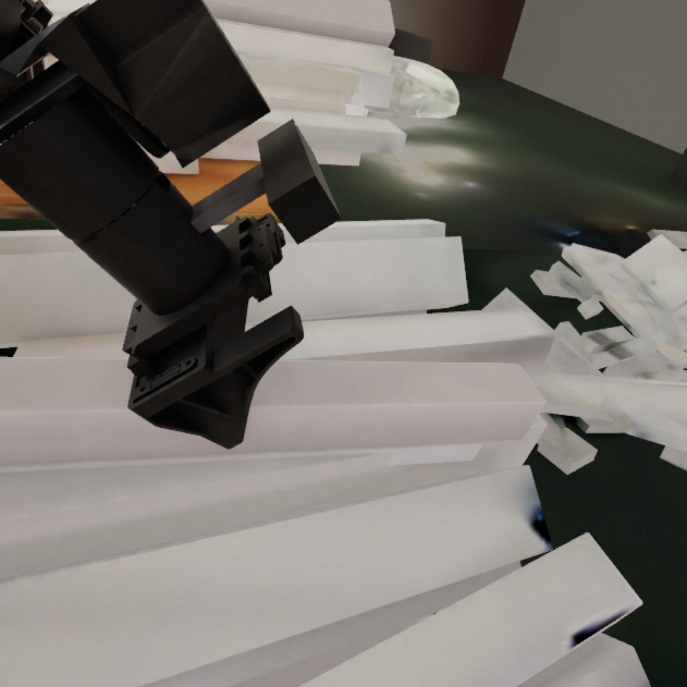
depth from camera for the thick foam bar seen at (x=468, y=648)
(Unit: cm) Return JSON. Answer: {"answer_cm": 32.7}
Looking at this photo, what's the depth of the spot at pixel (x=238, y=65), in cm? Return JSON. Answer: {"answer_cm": 19.5}
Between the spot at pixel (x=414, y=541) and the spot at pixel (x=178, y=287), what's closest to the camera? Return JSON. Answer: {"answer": "spot at pixel (x=178, y=287)"}
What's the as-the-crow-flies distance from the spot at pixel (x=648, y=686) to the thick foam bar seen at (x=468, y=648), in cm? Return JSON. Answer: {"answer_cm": 15.2}
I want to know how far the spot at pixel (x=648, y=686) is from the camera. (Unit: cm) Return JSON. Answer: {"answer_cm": 35.1}
